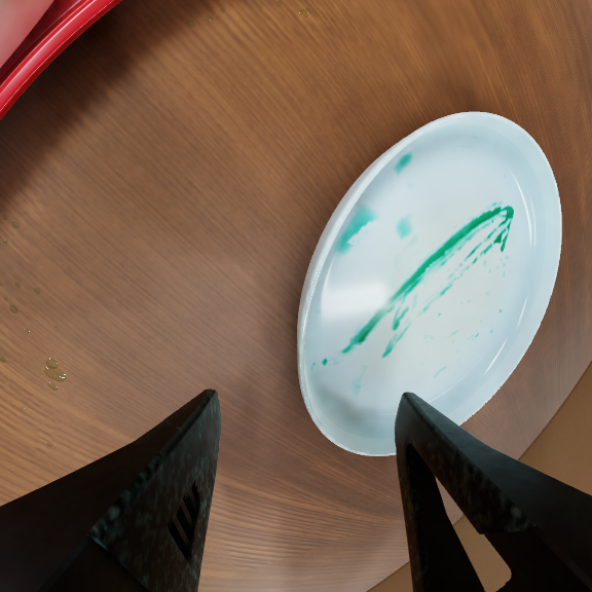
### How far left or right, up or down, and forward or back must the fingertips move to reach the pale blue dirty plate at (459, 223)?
right 0.075 m, up 0.034 m, forward 0.088 m

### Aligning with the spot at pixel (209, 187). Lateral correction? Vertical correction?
left 0.034 m, up 0.055 m

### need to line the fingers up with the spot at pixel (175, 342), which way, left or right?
left

